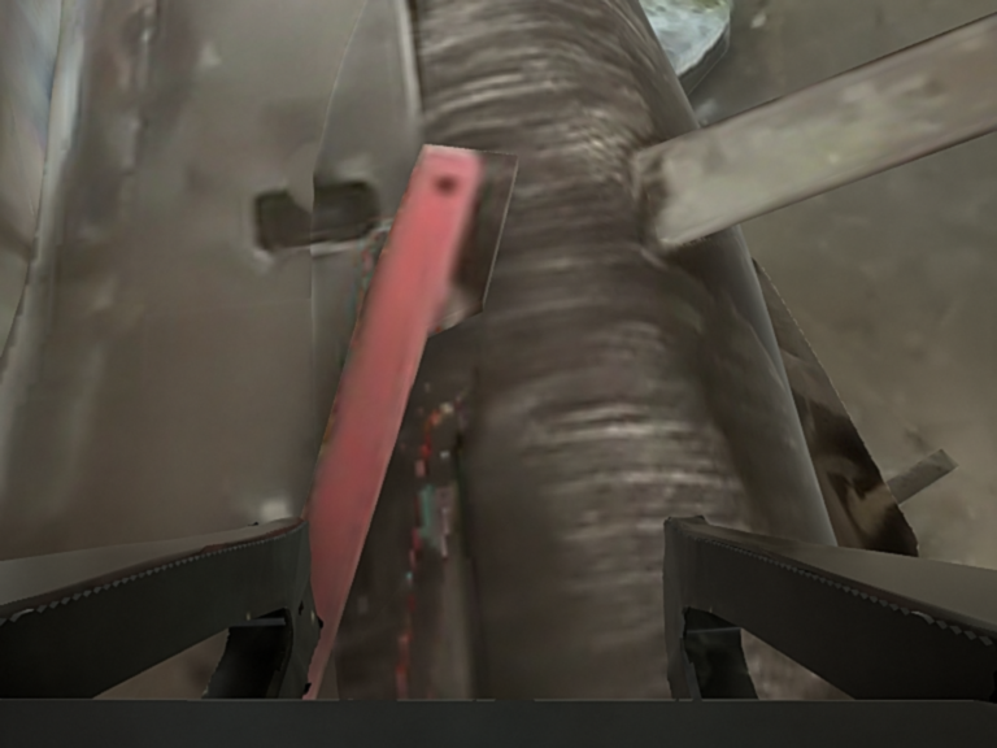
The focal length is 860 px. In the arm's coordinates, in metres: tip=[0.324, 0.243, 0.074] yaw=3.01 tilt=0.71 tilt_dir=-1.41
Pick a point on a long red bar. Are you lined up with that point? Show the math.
Long red bar: at (365, 421)
Where the gripper would land if lowered straight down: (522, 592)
Offset right in the picture ≈ -0.021 m
Offset up in the picture ≈ 0.024 m
Picture right, in the arm's axes = (cos(yaw), sin(yaw)) = (cos(3.01), sin(3.01)) = (-0.991, 0.131)
Picture up, in the arm's axes = (-sin(yaw), cos(yaw)) = (-0.131, -0.991)
Move = offset right * picture right + offset up * picture up = -0.021 * (-0.991, 0.131) + 0.024 * (-0.131, -0.991) = (0.018, -0.027) m
Goal = tip + move = (0.324, 0.243) + (0.018, -0.027) = (0.342, 0.216) m
Length of the move = sqrt(0.018^2 + (-0.027)^2) = 0.032 m
Lined up (within 0.02 m)? 0.032 >= 0.02, so no
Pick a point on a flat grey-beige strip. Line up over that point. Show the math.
Flat grey-beige strip: at (870, 111)
Where the gripper would land if lowered straight down: (522, 592)
Offset right in the picture ≈ 0.064 m
Offset up in the picture ≈ 0.085 m
Picture right, in the arm's axes = (cos(yaw), sin(yaw)) = (cos(3.01), sin(3.01)) = (-0.991, 0.131)
Picture up, in the arm's axes = (-sin(yaw), cos(yaw)) = (-0.131, -0.991)
Move = offset right * picture right + offset up * picture up = 0.064 * (-0.991, 0.131) + 0.085 * (-0.131, -0.991) = (-0.075, -0.076) m
Goal = tip + move = (0.324, 0.243) + (-0.075, -0.076) = (0.249, 0.167) m
Length of the move = sqrt((-0.075)^2 + (-0.076)^2) = 0.107 m
Lined up before the move (within 0.02 m)? 0.107 >= 0.02, so no
